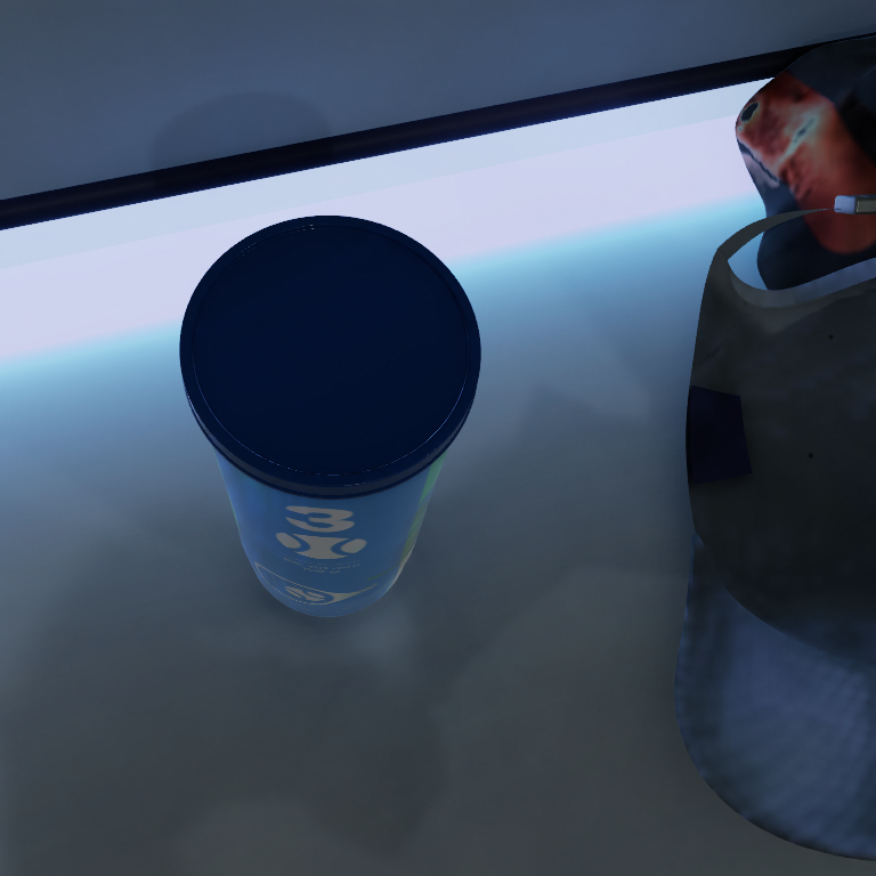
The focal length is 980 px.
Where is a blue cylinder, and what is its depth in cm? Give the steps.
Pixel: (402, 375)
Edge pixels: (179, 357), (481, 357)
Span in the image = 481 - 179 = 302 px
Actual span: about 7.8 cm
Distance = focal length * actual span / span in the image = 980 * 7.8 / 302 = 25.3 cm
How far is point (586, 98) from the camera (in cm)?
49.7
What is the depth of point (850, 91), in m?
0.487
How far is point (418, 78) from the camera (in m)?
0.451
